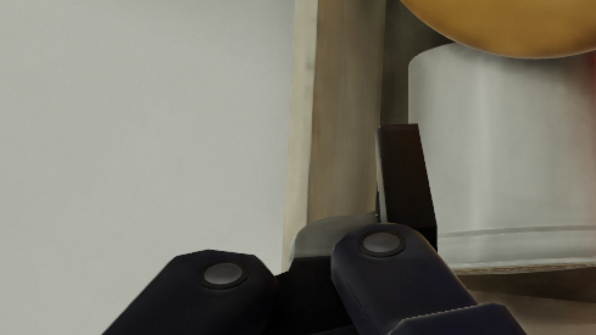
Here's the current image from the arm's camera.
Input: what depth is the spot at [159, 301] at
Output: Roughly 11.4 centimetres
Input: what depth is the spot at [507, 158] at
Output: Roughly 19.6 centimetres
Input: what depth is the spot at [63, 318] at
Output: Roughly 27.5 centimetres
